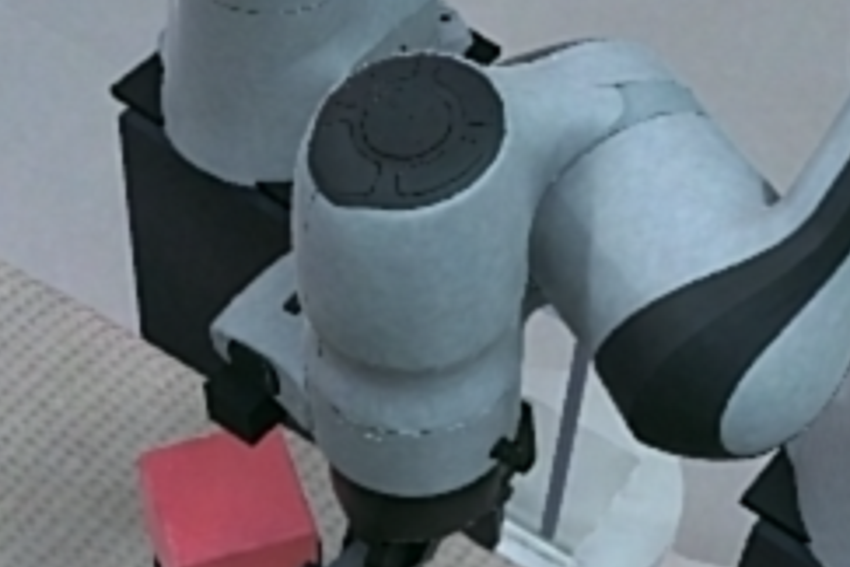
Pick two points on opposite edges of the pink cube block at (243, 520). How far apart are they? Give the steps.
Actual size ≈ 8.0 cm
Edge pixels: (154, 546), (307, 503)
Size in pixels = √((307 - 154)² + (546 - 503)²) = 159 px
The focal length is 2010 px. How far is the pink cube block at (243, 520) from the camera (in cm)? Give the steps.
Distance = focal length · actual size / size in pixels = 2010 · 8.0 / 159 = 101.1 cm
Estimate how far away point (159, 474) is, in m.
0.971
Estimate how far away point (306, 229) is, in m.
0.715
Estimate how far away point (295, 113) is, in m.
1.261
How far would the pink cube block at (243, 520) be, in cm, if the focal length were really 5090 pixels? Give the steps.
Distance = focal length · actual size / size in pixels = 5090 · 8.0 / 159 = 256.1 cm
